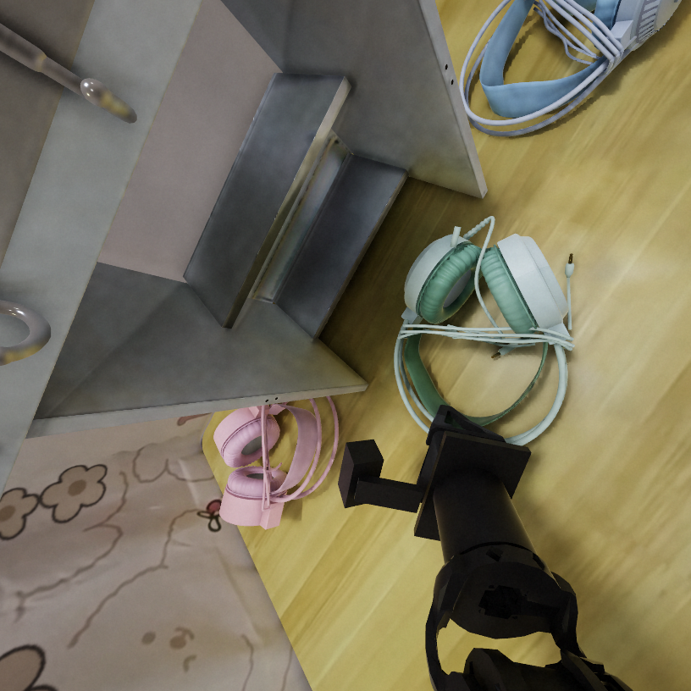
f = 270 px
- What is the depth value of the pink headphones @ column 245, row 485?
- Roughly 42.2 centimetres.
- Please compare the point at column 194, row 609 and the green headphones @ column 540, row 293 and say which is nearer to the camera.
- The green headphones @ column 540, row 293.
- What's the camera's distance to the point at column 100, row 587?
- Roughly 43.5 centimetres.
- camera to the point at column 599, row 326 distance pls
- Roughly 23.4 centimetres.
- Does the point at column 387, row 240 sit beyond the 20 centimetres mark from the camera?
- Yes.
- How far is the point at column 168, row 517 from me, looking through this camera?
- Roughly 53.4 centimetres.
